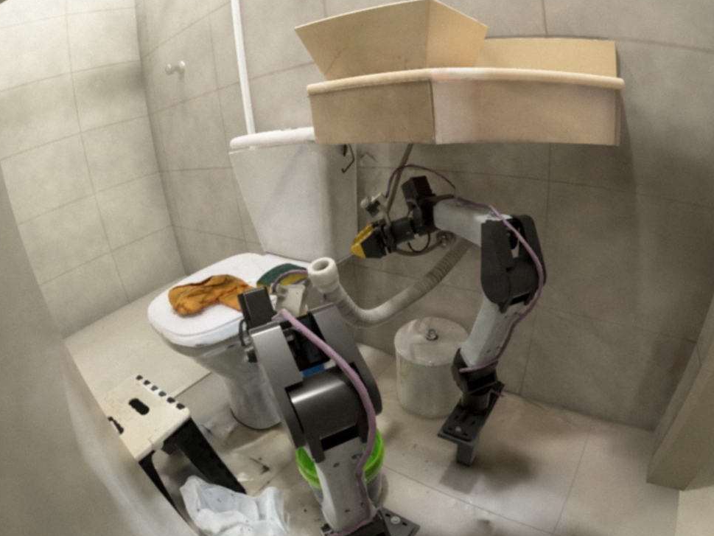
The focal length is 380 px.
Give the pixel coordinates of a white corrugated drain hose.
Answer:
(324, 270)

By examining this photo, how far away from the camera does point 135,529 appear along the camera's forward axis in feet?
0.735

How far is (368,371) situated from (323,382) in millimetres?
43

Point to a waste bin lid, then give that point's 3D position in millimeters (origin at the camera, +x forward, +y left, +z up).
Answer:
[433,343], at (986, -206, -202)

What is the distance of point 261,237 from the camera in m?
1.183

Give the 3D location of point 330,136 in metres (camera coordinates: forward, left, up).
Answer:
(0.670, 0.049, 0.243)

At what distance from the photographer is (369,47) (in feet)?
1.828

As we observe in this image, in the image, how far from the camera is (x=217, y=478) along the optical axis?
2.455 feet

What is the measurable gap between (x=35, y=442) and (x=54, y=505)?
0.136 ft

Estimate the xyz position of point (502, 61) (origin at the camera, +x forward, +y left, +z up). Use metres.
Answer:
(0.706, -0.323, 0.457)

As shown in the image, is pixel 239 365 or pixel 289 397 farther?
pixel 239 365

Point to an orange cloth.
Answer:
(183, 295)

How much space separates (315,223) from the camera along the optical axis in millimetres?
1005

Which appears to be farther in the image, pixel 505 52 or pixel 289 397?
pixel 505 52

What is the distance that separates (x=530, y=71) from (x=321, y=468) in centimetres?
60.3

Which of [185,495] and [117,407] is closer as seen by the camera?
[185,495]

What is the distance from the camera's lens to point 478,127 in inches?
21.22

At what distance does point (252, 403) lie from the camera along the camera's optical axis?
1.004 m

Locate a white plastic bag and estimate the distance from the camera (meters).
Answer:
(239, 518), 0.604 meters

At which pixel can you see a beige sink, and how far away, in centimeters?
(390, 72), 54.7 centimeters

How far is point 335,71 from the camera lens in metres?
0.627

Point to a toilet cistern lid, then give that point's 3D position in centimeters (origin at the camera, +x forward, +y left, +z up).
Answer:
[283,137], at (92.3, 19.0, 33.8)

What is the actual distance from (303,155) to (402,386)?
2.246ft
